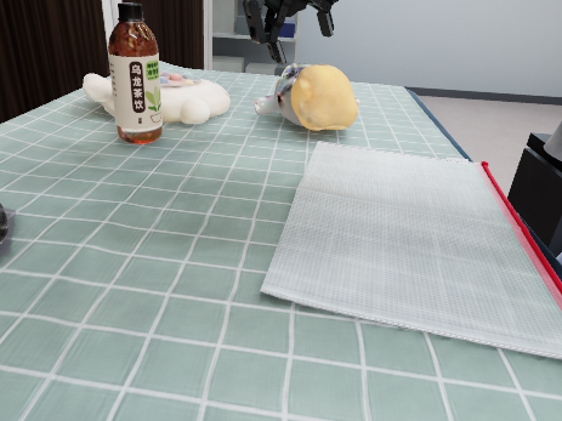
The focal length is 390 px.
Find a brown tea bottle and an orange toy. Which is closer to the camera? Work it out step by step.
Brown tea bottle: at (135, 77), depth: about 51.9 cm
Orange toy: at (307, 107), depth: about 59.5 cm
Compare the depths: 51.9 < 59.5
Answer: brown tea bottle
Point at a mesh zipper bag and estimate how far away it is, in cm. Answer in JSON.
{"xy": [424, 210], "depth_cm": 42.6}
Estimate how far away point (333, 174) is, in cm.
50.4
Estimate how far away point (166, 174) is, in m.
0.49
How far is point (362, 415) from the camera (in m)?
0.22
